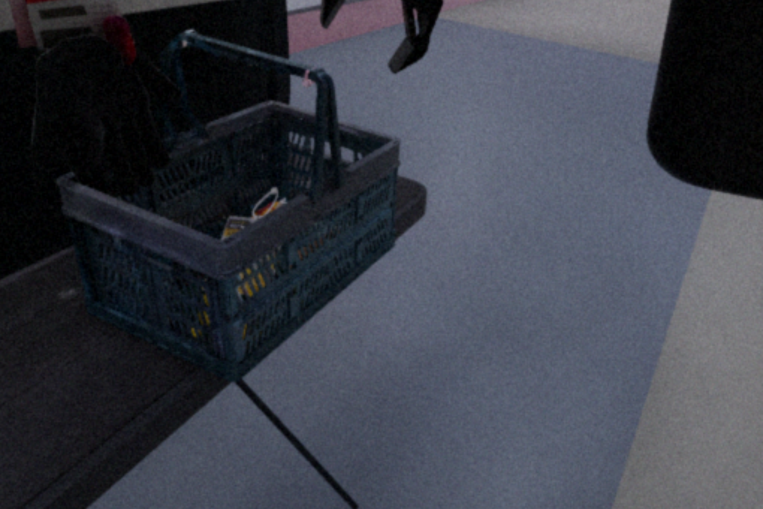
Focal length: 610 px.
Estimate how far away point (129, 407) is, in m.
0.529
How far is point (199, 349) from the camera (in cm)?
57.8
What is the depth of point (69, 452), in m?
0.485
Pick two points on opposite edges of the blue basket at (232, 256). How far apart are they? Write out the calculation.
Real size ~ 31.8 cm
Edge pixels: (127, 332), (333, 82)
Apparent size = sqrt((333 - 127)**2 + (332 - 82)**2) = 324 px
